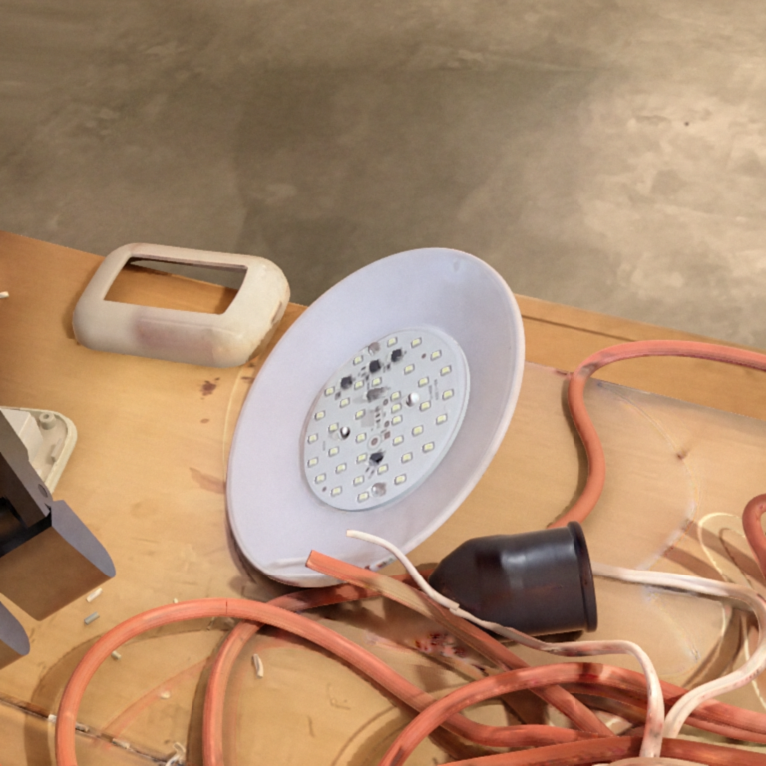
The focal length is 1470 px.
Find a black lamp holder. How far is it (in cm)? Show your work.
Pixel: (509, 574)
Edge pixels: (446, 599), (593, 575)
Apparent span = √((593 − 446)² + (599 − 575)²) = 149 px
Physical span ≈ 5.4 cm
Distance = focal length × physical span / apparent span = 1470 × 5.4 / 149 = 53.3 cm
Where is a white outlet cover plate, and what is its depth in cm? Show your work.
Pixel: (236, 332)
Edge pixels: (82, 292), (282, 317)
Apparent span = √((282 − 82)² + (317 − 292)²) = 202 px
Physical span ≈ 9.7 cm
Distance = focal length × physical span / apparent span = 1470 × 9.7 / 202 = 70.6 cm
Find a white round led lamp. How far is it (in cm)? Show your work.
Pixel: (344, 448)
Edge pixels: (264, 574), (483, 261)
Apparent span = √((483 − 264)² + (574 − 261)²) = 382 px
Physical span ≈ 15.3 cm
Distance = focal length × physical span / apparent span = 1470 × 15.3 / 382 = 58.9 cm
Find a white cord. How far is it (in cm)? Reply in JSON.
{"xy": [649, 749], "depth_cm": 45.9}
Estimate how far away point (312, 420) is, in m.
0.62
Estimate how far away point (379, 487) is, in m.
0.57
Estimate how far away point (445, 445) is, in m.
0.57
